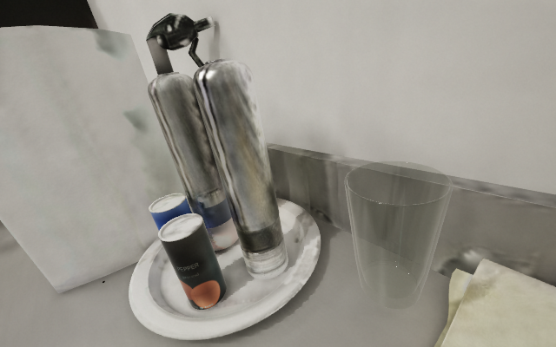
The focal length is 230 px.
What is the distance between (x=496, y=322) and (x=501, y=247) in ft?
0.178

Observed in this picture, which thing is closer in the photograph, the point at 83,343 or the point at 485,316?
the point at 485,316

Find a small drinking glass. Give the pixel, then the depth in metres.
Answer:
[399,235], 0.160 metres

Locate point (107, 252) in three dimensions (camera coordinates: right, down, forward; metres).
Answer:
(-0.218, 0.101, 0.295)

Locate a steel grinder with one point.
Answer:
(224, 104)

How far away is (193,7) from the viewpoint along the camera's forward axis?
39.7 centimetres

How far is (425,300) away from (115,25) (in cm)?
107.5

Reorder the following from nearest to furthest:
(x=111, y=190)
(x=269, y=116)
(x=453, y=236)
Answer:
(x=453, y=236) < (x=111, y=190) < (x=269, y=116)

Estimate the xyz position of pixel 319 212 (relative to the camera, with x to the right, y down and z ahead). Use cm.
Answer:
(5.9, 5.6, 33.0)

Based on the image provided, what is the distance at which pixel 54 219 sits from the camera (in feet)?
0.852

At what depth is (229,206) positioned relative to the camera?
22.5 cm

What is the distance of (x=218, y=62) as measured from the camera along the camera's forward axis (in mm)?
176

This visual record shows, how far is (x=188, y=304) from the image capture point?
0.789 feet

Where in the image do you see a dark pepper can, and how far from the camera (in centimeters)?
(198, 275), 21.4 centimeters

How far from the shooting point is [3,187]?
0.768 feet

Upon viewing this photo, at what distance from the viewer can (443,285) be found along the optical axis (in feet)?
0.710

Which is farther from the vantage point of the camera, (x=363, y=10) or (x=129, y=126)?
(x=129, y=126)

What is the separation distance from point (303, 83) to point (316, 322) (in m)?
0.256

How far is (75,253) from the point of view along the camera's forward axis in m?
0.279

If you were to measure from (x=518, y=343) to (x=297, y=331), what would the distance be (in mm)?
155
